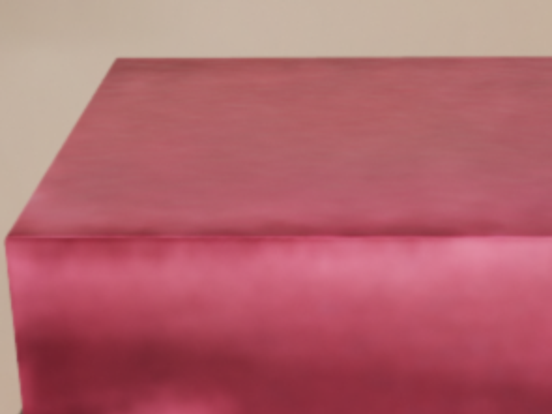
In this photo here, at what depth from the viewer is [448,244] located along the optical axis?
0.118m

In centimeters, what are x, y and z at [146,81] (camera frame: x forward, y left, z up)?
(16.5, 1.5, 1.4)

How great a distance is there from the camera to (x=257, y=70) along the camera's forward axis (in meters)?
0.169

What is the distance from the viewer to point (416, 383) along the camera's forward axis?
4.82 inches

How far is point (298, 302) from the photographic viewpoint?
0.120 meters

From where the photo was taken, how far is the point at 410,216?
122 mm

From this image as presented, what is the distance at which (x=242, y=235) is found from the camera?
0.391ft

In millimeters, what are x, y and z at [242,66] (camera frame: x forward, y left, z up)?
(170, 4, 16)

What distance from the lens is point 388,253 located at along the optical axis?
119 millimetres

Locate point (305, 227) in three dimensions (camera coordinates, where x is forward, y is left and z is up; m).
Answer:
(0.120, -0.002, -0.002)

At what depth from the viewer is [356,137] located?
0.144 m

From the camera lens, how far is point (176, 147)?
0.142m
